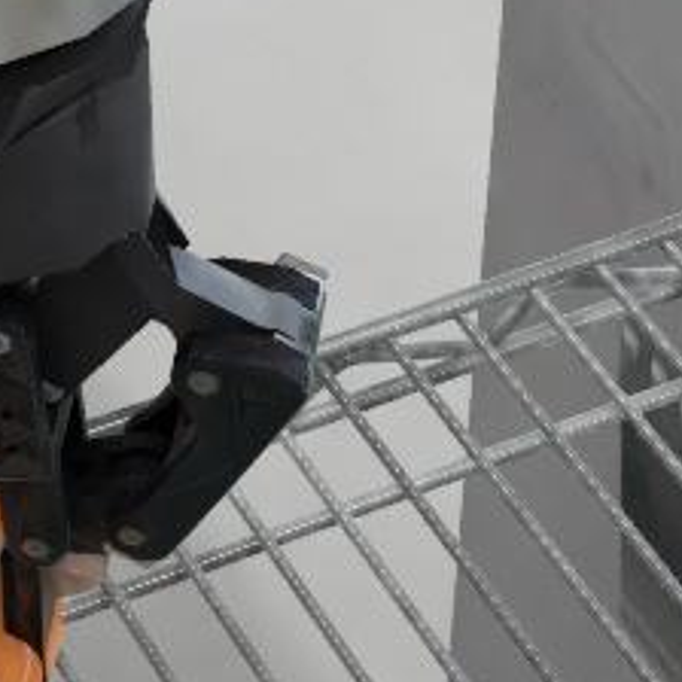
- what is distance of the point at (x=117, y=111) to the camera
I need it in centimeters.
- 63.1 cm
- what is distance of the point at (x=531, y=409) to the camera
I need it in centimeters.
- 95.7 cm
- what is distance of the point at (x=461, y=583) to the camera
I need it in centimeters.
- 148.0 cm
- what is distance of the point at (x=531, y=260) to the camera
I need it in centimeters.
- 132.8 cm
- what is distance of the point at (x=98, y=196) to the camera
I need it in centimeters.
- 63.6 cm
- what is distance of the point at (x=564, y=646) to the camera
I need it in centimeters.
- 140.5 cm
